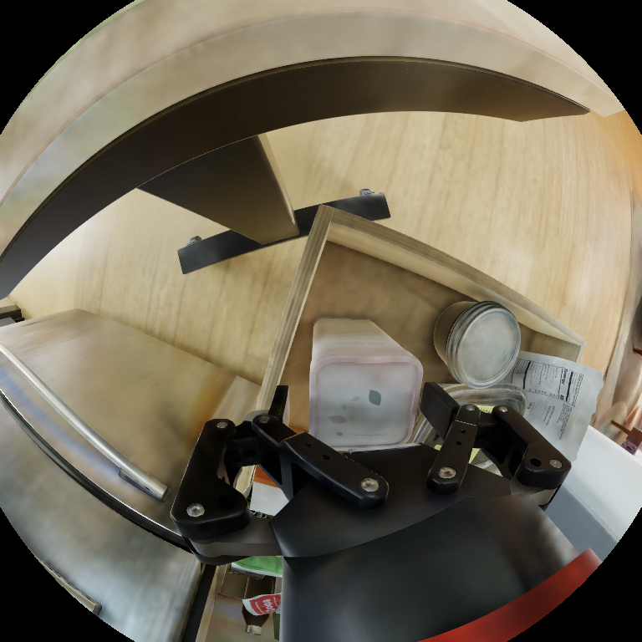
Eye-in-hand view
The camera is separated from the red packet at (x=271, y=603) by 7.0 inches.
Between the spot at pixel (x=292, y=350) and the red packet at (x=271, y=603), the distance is 13.5 inches.
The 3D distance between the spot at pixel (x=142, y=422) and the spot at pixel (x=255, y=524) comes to 20.2 inches.
